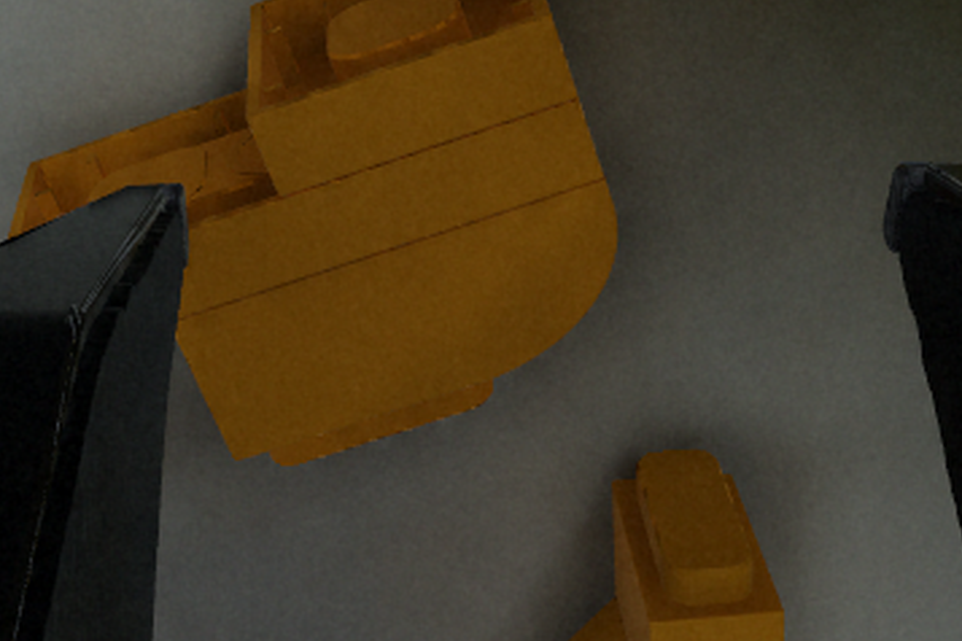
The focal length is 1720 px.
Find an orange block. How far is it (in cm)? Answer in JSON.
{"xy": [351, 276], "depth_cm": 17.3}
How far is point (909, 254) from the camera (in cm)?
10.3
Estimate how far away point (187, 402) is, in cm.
21.5
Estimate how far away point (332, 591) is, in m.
0.227
